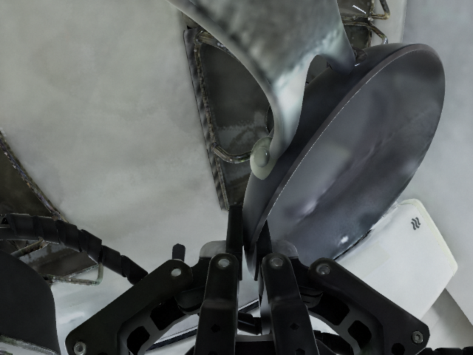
which direction should the robot hand go, and how much, to face the burner grate at pixel (386, 17) straight on
Report lengths in meters. Leave out the unit. Use signs: + is right and down.
Answer:
0.153, -0.155
distance from camera to the burner grate at pixel (386, 17) in meters? Leave out the unit.
Answer:
0.160
